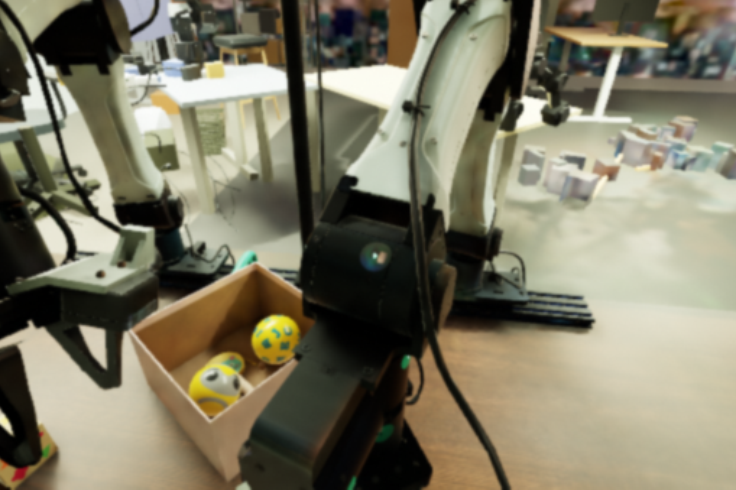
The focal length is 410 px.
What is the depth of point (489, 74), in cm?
30.7
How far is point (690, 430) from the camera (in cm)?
49.3
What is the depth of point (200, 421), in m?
0.41
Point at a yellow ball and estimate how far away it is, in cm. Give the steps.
Location: (268, 341)
Edge pixels: (266, 362), (284, 316)
Size in the image = √((284 − 266)² + (362 − 316)²) = 49 px
True size ≈ 6.3 cm
Distance = focal length × true size / size in the image = 410 × 6.3 / 49 = 52.7 cm
